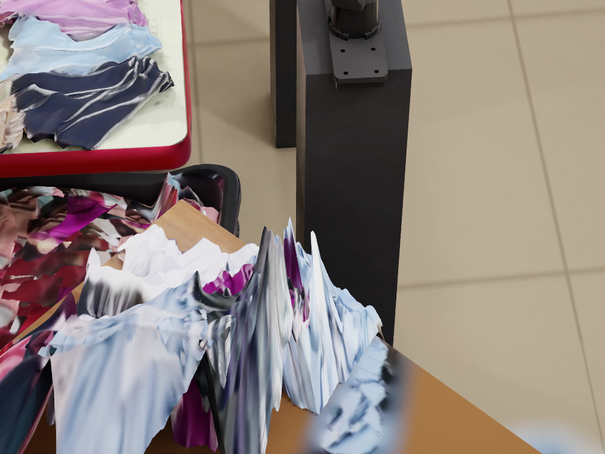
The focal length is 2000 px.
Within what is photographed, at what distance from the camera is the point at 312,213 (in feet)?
9.298

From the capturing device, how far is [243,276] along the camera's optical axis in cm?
229.9

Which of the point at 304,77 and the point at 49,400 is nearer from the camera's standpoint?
the point at 49,400

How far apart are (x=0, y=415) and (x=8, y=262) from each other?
20.74 inches

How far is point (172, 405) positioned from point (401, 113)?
0.670 m

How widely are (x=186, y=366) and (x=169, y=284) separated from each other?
7.65 inches

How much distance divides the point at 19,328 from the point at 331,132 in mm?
494

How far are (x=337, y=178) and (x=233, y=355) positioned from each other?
635 mm

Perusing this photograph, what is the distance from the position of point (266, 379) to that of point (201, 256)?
26.0 centimetres

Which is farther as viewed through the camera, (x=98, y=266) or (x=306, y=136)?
(x=306, y=136)

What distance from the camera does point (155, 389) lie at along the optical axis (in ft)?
7.171

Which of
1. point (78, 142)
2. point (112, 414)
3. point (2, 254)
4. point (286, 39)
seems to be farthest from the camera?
point (286, 39)

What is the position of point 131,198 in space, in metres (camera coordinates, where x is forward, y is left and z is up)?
(2.793, 0.239, 0.039)

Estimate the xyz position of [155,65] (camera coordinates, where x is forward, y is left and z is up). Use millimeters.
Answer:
(2573, 189, 208)

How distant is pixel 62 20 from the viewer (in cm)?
263.6

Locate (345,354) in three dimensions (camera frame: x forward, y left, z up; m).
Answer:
(2.330, -0.051, -0.148)

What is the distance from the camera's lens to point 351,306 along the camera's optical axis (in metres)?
2.390

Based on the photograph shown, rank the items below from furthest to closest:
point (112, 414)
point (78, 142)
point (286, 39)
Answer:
point (286, 39), point (78, 142), point (112, 414)

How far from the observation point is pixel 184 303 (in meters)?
2.217

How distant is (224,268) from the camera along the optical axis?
2388 mm

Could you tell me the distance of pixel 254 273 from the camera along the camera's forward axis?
7.367ft

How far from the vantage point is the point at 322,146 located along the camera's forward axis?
272.4 cm

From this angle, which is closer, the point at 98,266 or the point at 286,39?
the point at 98,266
